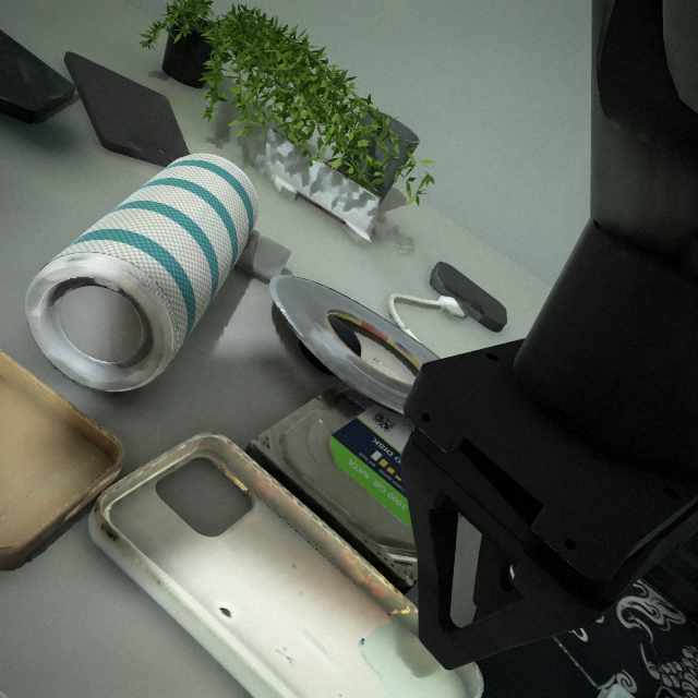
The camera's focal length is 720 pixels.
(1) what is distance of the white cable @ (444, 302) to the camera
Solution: 24.6 in.
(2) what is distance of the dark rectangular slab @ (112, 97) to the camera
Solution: 24.3 in.
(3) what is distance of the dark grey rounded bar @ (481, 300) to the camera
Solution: 26.0 in.
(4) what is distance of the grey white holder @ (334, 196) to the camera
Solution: 25.9 in.
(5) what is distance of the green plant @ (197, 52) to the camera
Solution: 28.9 in.
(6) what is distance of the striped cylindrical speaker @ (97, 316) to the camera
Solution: 13.0 in.
